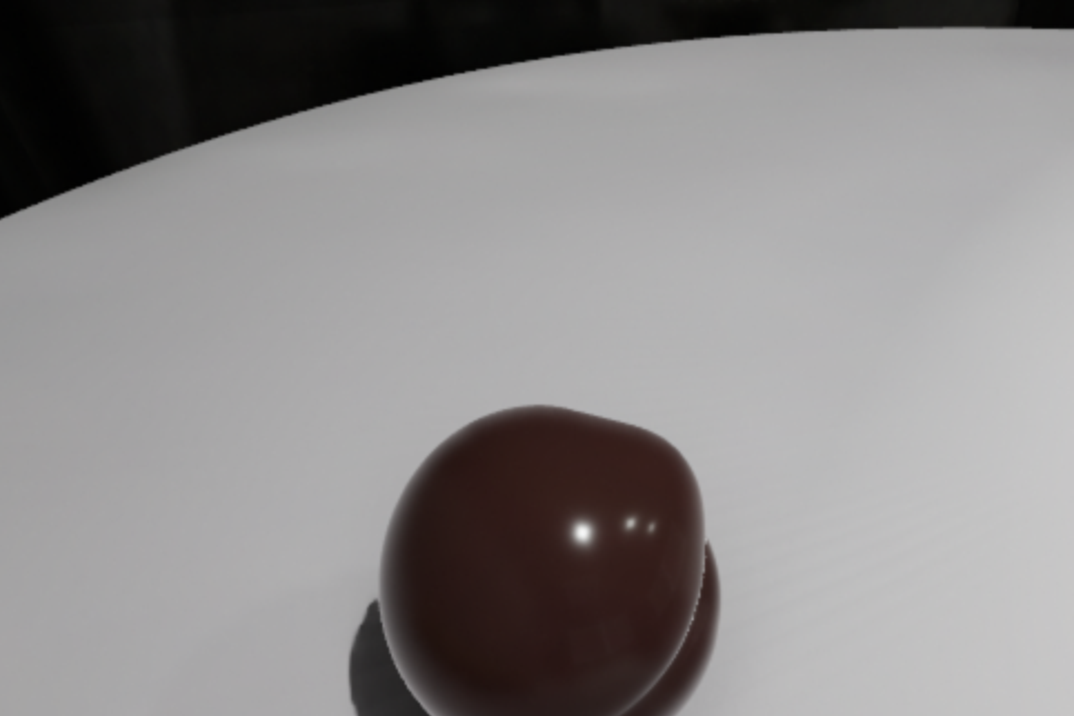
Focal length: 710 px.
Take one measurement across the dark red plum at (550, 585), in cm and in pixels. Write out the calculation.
True size ≈ 4.7 cm
Edges: (378, 585), (719, 585)
Apparent size = 719 − 378 = 341 px
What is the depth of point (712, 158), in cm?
34.6
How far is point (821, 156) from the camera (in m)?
0.344
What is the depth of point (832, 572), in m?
0.142
